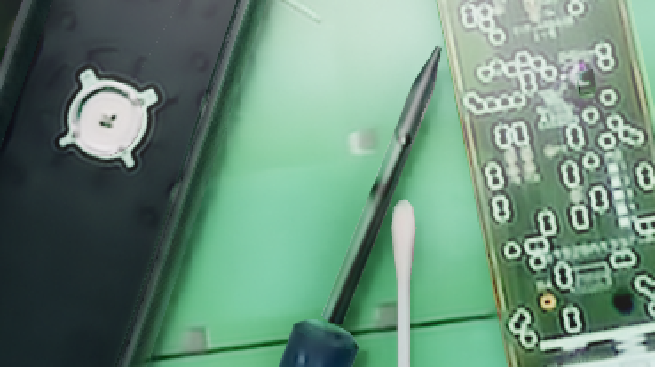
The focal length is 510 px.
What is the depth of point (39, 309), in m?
0.104
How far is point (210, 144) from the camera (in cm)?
10.2
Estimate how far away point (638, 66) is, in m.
0.100
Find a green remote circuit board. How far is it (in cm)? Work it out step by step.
Position in the image: (531, 0)
Edge pixels: (465, 152), (654, 112)
Apparent size = √((654 - 465)² + (152 - 112)²) = 193 px
Real size ≈ 3.7 cm
Depth = focal length · real size / apparent size = 510 · 3.7 / 193 = 9.8 cm
